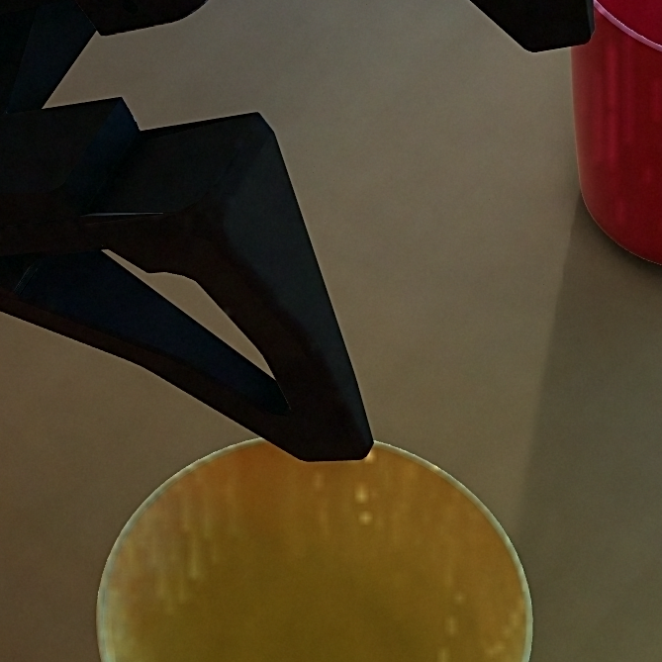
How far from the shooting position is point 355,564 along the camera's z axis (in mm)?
476

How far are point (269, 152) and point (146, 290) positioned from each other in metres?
0.052

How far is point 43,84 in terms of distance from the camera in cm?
37.5

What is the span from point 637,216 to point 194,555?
15.9 centimetres

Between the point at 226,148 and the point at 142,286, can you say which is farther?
the point at 142,286

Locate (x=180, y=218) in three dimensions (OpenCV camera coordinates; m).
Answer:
(-0.020, -0.015, 0.332)

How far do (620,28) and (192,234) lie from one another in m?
0.206

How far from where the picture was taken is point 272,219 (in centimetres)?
34.7

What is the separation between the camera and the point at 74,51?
381 mm

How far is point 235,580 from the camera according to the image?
0.476 meters

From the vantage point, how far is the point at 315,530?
47.1 cm

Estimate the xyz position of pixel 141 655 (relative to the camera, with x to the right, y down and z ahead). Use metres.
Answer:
(-0.035, 0.060, 0.457)

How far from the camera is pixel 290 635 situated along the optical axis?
0.494 m

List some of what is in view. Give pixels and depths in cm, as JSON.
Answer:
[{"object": "yellow plastic cup", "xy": [378, 645], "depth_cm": 49.1}]

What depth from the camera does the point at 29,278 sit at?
1.232ft

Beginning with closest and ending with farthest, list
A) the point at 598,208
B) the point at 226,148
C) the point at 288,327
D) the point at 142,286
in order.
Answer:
the point at 226,148 < the point at 288,327 < the point at 142,286 < the point at 598,208

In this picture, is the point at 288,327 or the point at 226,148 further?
the point at 288,327

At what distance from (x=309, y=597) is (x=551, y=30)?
121 millimetres
